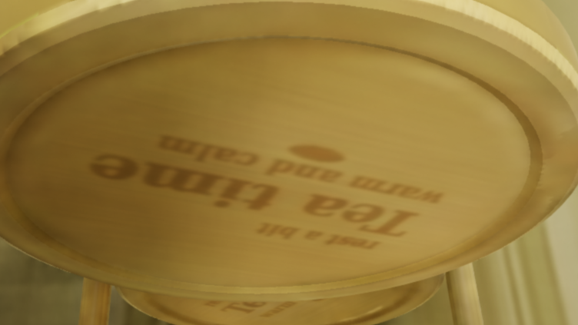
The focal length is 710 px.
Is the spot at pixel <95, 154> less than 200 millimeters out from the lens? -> Yes
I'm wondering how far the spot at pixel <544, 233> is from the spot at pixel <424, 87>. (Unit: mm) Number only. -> 186
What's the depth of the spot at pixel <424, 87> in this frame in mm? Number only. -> 68
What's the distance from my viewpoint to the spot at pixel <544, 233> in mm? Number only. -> 236
